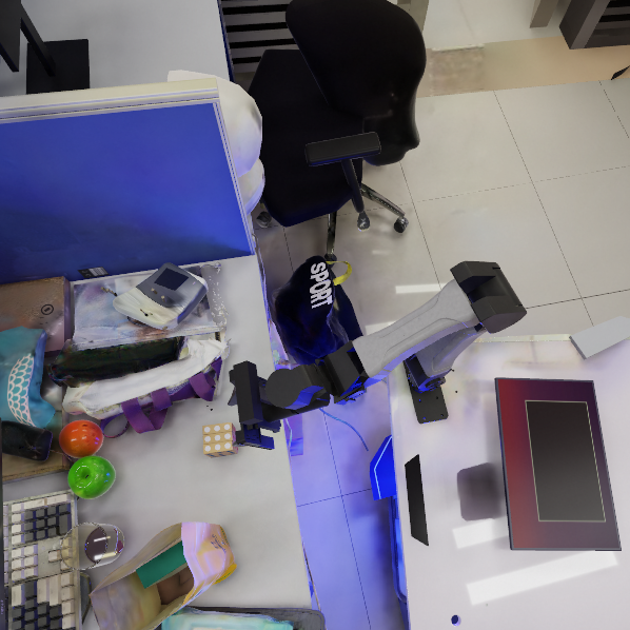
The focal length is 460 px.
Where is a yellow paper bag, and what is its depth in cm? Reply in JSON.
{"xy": [215, 558], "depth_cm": 77.2}
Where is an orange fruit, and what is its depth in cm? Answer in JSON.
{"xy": [84, 434], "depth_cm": 89.3}
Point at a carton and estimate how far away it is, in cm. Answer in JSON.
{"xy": [44, 297], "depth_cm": 102.2}
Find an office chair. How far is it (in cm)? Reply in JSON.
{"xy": [326, 148], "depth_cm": 139.9}
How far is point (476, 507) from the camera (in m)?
0.97
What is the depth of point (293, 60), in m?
1.68
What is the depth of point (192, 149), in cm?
79.8
